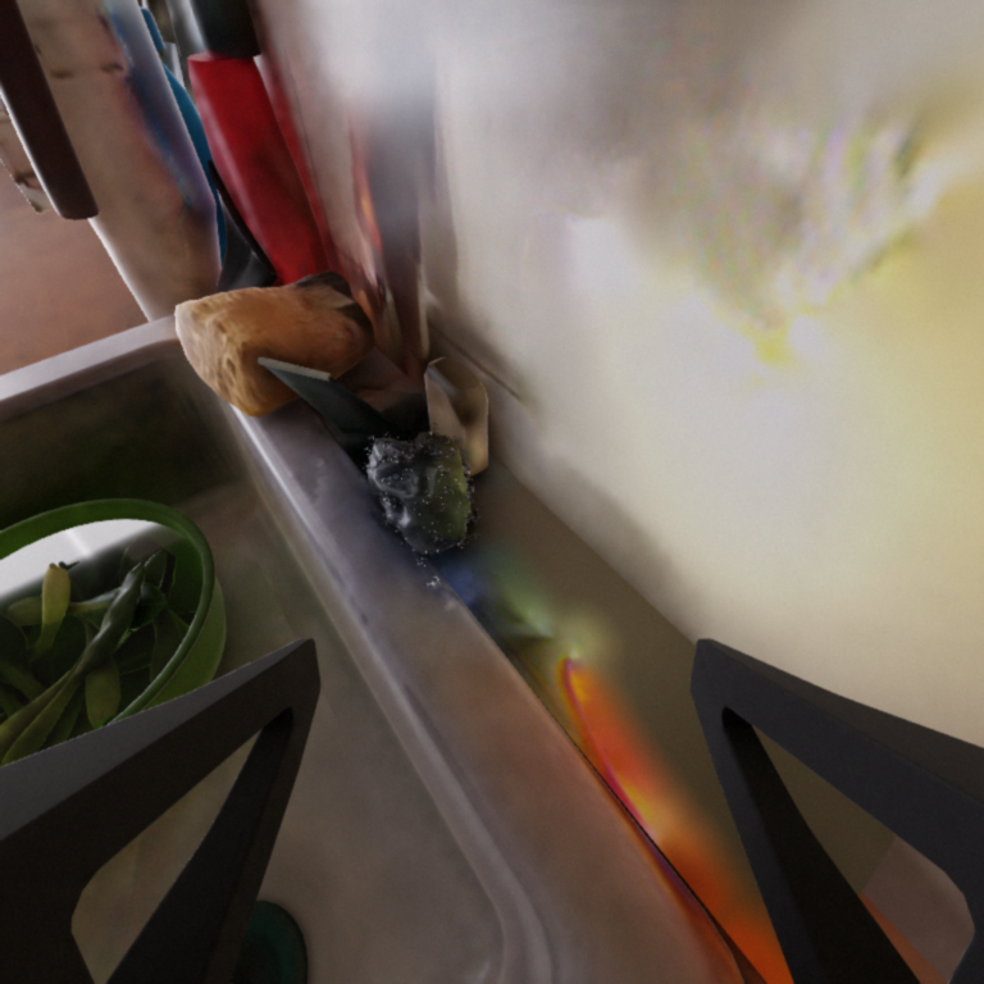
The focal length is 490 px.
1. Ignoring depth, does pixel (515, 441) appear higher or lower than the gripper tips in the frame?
higher
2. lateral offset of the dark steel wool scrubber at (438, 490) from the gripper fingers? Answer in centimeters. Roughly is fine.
left by 3 cm
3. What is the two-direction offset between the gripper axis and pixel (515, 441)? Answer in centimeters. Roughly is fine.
right by 1 cm; up by 1 cm
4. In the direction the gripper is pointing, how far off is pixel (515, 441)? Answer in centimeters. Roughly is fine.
approximately 16 cm
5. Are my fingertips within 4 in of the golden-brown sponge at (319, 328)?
no
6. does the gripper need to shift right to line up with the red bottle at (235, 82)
no
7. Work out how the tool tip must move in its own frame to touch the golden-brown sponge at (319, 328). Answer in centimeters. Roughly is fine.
left by 10 cm; up by 7 cm; forward by 20 cm
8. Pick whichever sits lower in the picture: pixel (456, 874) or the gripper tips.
pixel (456, 874)
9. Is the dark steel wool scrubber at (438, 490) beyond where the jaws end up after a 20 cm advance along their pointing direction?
no
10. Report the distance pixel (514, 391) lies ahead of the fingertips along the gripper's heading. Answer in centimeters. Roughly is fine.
approximately 15 cm
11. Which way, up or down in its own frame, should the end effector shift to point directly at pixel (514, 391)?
up
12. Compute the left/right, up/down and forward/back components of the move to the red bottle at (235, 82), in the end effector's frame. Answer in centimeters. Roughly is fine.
left by 15 cm; up by 20 cm; forward by 25 cm
